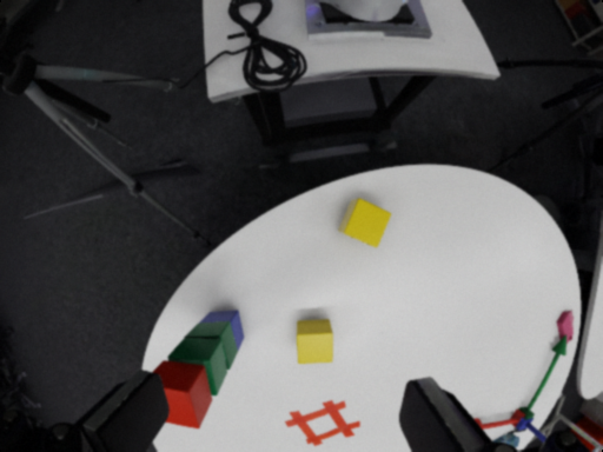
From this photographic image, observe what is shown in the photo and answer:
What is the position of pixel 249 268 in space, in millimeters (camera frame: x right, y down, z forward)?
(-77, 63, 372)

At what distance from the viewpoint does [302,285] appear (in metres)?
0.37

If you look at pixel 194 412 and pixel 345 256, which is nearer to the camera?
pixel 194 412

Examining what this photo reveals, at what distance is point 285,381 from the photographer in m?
0.38

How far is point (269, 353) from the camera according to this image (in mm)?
377

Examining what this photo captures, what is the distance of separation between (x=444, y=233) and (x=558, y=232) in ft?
1.16

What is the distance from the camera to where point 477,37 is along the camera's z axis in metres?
0.38

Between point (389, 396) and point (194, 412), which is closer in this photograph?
point (194, 412)

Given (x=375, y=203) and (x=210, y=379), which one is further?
(x=375, y=203)

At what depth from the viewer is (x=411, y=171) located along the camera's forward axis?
1.218 feet

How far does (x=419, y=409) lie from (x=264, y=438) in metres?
0.50

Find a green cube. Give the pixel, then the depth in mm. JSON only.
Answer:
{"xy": [207, 350], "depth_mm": 243}

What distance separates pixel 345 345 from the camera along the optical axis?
378 millimetres

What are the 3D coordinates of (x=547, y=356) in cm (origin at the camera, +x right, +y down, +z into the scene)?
(63.7, 33.7, 39.1)

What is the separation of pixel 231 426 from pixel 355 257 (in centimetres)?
40.3

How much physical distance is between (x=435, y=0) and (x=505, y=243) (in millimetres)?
549

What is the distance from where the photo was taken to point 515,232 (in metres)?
0.38

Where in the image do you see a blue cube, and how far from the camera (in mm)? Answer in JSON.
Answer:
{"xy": [234, 313], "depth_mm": 354}

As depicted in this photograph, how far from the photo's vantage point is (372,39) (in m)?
0.37
